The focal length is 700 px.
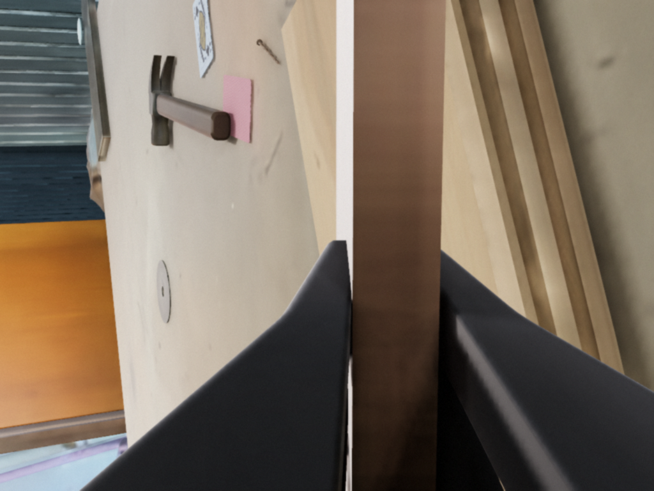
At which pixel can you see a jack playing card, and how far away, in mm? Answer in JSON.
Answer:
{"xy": [205, 32], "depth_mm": 741}

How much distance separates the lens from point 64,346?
1.62m

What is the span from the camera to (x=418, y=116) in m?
0.08

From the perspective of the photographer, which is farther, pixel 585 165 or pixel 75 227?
pixel 75 227

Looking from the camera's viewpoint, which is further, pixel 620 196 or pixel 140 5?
pixel 140 5

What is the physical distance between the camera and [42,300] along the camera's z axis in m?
1.63

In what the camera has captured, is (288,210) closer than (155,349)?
Yes

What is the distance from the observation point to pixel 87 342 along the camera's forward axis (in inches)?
64.83

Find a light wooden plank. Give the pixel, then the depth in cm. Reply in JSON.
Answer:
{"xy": [536, 91], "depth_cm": 27.8}

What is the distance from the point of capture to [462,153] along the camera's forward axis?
0.27 meters

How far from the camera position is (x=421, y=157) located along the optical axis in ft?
0.26

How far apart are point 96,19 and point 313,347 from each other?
5.390ft

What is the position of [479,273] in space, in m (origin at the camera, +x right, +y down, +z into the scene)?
(0.059, 0.011, 0.268)

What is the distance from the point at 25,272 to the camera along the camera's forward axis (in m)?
1.64

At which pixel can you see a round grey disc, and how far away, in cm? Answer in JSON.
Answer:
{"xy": [166, 312], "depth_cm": 103.0}

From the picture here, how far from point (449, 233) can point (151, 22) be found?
0.85 meters

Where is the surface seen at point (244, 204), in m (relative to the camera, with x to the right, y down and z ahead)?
(-0.079, -0.039, 0.665)

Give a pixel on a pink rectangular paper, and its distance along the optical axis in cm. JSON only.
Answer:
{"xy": [241, 131], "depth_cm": 65.2}

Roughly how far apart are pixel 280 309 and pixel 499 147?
0.34 metres

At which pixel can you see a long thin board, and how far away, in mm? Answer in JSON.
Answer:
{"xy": [91, 27], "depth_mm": 1533}

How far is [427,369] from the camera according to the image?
0.08 meters

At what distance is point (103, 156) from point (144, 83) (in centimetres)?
50.1
